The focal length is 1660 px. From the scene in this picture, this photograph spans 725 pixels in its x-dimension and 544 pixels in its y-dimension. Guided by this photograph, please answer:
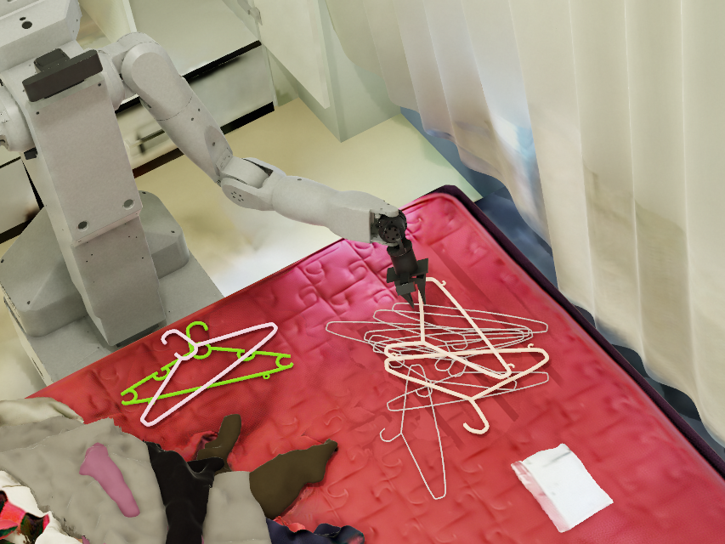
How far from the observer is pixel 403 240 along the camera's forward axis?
392.9cm

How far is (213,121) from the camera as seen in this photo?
4.000 metres

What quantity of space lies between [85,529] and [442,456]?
80.6 cm

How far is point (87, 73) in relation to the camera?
11.774 ft

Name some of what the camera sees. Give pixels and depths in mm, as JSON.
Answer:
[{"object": "wardrobe door", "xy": [295, 42], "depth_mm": 4784}, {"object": "white packet", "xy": [557, 467], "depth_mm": 3677}, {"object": "pink plastic hanger", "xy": [256, 347], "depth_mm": 3977}, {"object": "olive garment", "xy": [278, 485], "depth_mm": 3675}, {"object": "grey garment", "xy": [49, 469], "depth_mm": 3654}, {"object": "peach hanger", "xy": [440, 286], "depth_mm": 4037}]

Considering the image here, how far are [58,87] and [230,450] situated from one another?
90.8cm

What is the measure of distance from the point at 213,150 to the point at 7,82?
0.557m

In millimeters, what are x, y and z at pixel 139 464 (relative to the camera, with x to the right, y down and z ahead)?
(-486, 420, 3630)

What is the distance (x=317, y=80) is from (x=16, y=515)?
1.693 meters

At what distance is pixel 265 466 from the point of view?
3.713 m

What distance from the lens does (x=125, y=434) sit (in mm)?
3776

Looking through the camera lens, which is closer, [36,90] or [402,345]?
[36,90]

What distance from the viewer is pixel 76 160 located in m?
3.770

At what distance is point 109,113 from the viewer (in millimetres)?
3734

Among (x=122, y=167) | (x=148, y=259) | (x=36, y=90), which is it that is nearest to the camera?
(x=36, y=90)

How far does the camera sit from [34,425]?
3.870 m

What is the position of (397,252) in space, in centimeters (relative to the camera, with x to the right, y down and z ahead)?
(8.1, -4.5, 387.4)
